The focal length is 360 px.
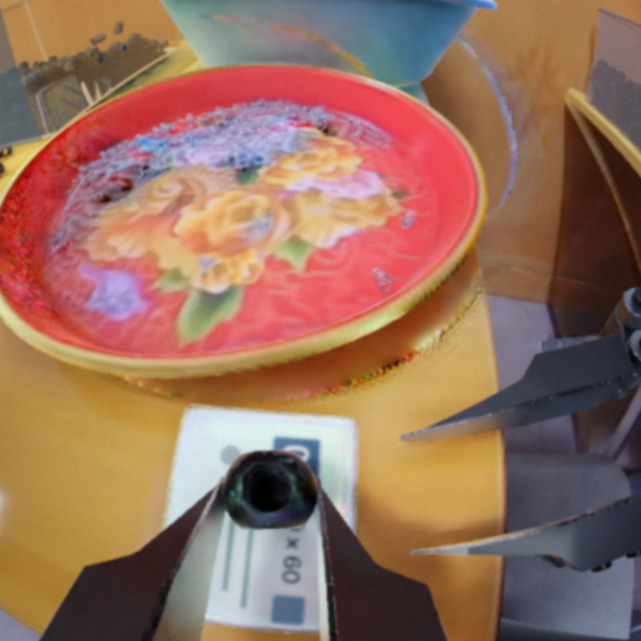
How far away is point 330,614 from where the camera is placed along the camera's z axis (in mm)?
30

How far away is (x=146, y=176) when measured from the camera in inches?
6.41

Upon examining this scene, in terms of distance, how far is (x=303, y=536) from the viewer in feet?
0.264

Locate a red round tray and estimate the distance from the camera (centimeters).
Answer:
(265,238), 13.7 centimeters

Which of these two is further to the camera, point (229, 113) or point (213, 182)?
point (229, 113)

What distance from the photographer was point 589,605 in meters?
0.222

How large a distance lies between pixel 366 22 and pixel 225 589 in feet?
0.903

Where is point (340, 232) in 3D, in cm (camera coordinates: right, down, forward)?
(0.8, -3.5, 14.0)

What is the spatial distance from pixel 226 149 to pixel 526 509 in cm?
39.6

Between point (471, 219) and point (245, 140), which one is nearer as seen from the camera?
point (471, 219)

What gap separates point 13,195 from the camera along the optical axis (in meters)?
0.122

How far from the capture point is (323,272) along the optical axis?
0.419ft

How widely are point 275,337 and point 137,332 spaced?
1.84 inches

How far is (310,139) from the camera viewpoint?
7.23 inches

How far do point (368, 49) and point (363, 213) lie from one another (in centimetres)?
14.5

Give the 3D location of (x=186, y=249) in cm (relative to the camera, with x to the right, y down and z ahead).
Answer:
(-5.2, -2.7, 13.2)

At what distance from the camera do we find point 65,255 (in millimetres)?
130

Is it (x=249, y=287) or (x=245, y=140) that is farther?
(x=245, y=140)
